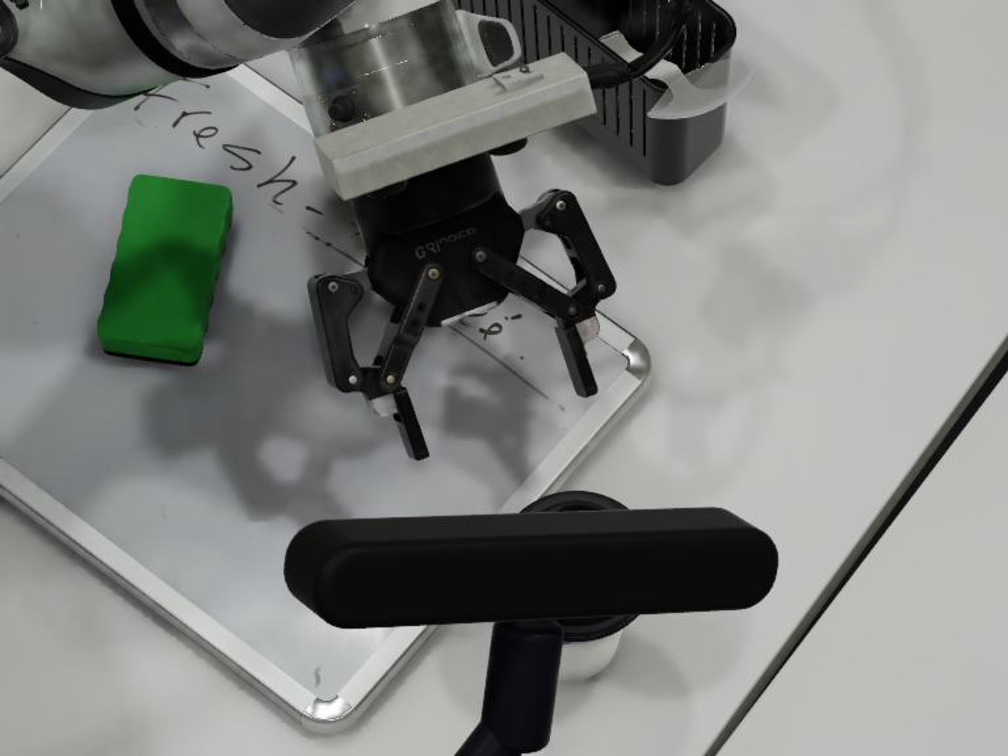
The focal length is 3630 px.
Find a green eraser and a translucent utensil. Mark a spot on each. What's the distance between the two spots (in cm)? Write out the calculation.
Green eraser: pixel (158, 231), depth ≈ 196.7 cm
Translucent utensil: pixel (727, 83), depth ≈ 187.1 cm
Difference across the image ≈ 31.6 cm
Depth difference = 196.7 − 187.1 = 9.6 cm
Total distance = √(difference across the image² + depth difference²) = √(31.6² + 9.6²) = 33.0 cm
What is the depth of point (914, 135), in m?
2.056
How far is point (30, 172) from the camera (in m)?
2.008
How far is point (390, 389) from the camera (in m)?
1.812
